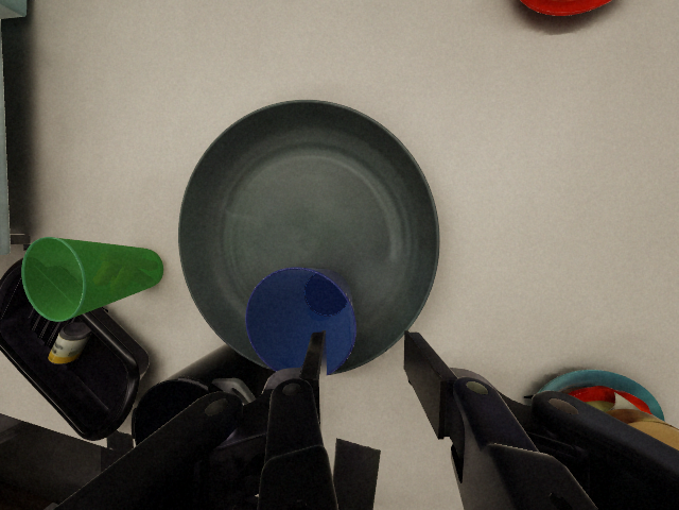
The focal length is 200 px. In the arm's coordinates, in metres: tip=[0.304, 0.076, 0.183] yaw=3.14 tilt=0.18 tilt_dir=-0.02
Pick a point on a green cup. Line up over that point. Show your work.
Green cup: pixel (76, 288)
Where the gripper would land: (371, 295)
Gap right in the image: about -0.316 m
Gap up in the image: about 0.003 m
Image right, in the arm's axes = (cos(yaw), sin(yaw)) = (cos(3.14), sin(3.14)) = (-1.000, 0.002)
Image up, in the arm's axes = (-sin(yaw), cos(yaw)) = (-0.002, -1.000)
Move = gap right * image right + gap up * image up = -0.316 * (-1.000, 0.002) + 0.003 * (-0.002, -1.000) = (0.316, -0.004) m
Goal = tip + move = (0.304, 0.076) + (0.316, -0.004) = (0.620, 0.072) m
Length of the move = sqrt(0.316^2 + (-0.004)^2) = 0.316 m
Lined up before moving (within 0.02 m)? 0.316 >= 0.02, so no
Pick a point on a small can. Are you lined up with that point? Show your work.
Small can: pixel (70, 346)
Where the gripper would land: (371, 295)
Gap right in the image: about -0.391 m
Gap up in the image: about -0.084 m
Image right, in the arm's axes = (cos(yaw), sin(yaw)) = (cos(3.14), sin(3.14)) = (-1.000, 0.002)
Image up, in the arm's axes = (-sin(yaw), cos(yaw)) = (-0.002, -1.000)
Move = gap right * image right + gap up * image up = -0.391 * (-1.000, 0.002) + (-0.084) * (-0.002, -1.000) = (0.391, 0.083) m
Goal = tip + move = (0.304, 0.076) + (0.391, 0.083) = (0.695, 0.159) m
Length of the move = sqrt(0.391^2 + 0.083^2) = 0.400 m
Lined up (within 0.02 m)? 0.400 >= 0.02, so no
